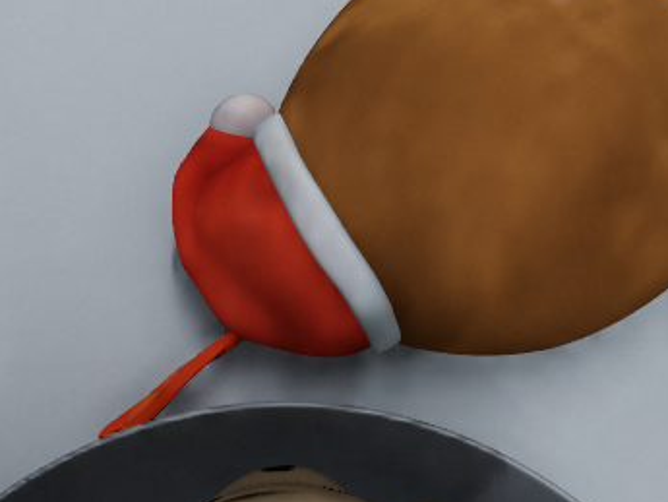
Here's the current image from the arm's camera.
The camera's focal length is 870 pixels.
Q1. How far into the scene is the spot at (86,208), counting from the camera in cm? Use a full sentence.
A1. The range from the camera to the spot at (86,208) is 24.2cm.

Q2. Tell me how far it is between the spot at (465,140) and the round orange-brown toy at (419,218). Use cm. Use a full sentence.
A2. The straight-line distance between the spot at (465,140) and the round orange-brown toy at (419,218) is 1.7cm.

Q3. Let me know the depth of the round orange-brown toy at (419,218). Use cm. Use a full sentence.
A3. Seen from the camera, the round orange-brown toy at (419,218) lies at a depth of 16.5cm.

